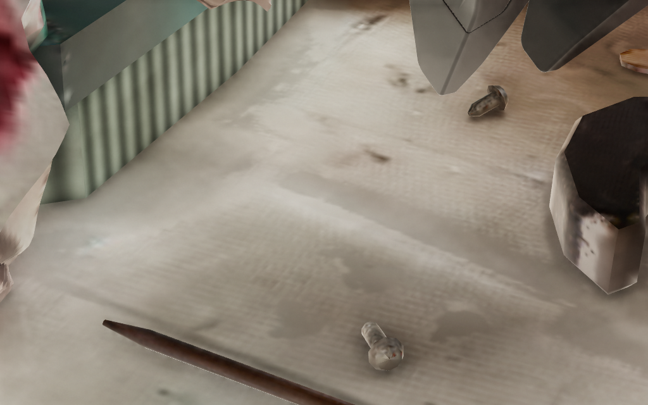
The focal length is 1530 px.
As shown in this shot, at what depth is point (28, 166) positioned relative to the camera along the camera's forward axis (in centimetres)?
28.9

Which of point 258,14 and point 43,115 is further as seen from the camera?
point 258,14

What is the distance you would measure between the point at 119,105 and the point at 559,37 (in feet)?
0.344

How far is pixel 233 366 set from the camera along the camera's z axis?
11.05 inches

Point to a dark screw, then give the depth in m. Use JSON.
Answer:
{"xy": [488, 104], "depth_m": 0.393}

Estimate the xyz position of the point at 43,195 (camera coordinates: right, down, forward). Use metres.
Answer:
(-0.065, -0.002, 0.355)

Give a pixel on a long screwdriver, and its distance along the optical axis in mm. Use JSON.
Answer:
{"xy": [204, 363], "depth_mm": 283}

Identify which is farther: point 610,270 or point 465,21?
point 610,270

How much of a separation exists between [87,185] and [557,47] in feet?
0.370

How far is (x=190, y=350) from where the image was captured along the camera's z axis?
28.4 centimetres

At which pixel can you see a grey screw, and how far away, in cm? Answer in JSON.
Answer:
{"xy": [391, 355], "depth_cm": 30.0}

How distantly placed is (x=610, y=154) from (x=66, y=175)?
12.5 cm

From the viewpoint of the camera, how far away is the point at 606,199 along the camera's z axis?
32.7cm

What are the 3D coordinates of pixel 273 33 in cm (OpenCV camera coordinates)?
(-1.4, -4.8, 43.6)

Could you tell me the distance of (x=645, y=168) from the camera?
33.9 cm

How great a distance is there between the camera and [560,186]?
0.341 m

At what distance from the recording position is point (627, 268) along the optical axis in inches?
12.68

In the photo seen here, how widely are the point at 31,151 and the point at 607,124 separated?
0.455 feet

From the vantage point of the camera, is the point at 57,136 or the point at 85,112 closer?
the point at 57,136

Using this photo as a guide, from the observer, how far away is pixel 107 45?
1.131 feet
